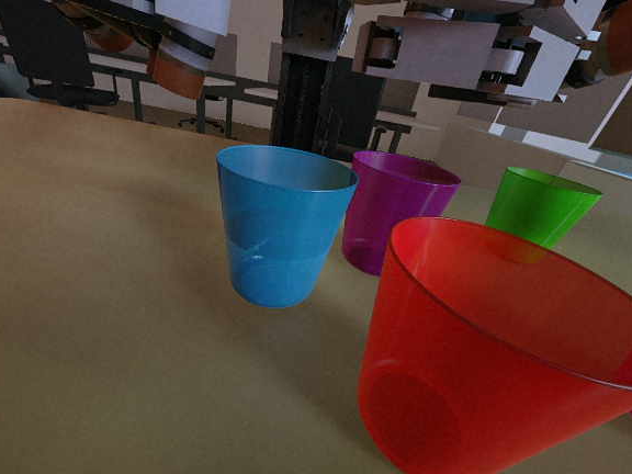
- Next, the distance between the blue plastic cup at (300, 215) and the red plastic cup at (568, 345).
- 11.3cm
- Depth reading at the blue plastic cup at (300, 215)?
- 12.8cm
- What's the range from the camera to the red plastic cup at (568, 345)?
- 10.5cm
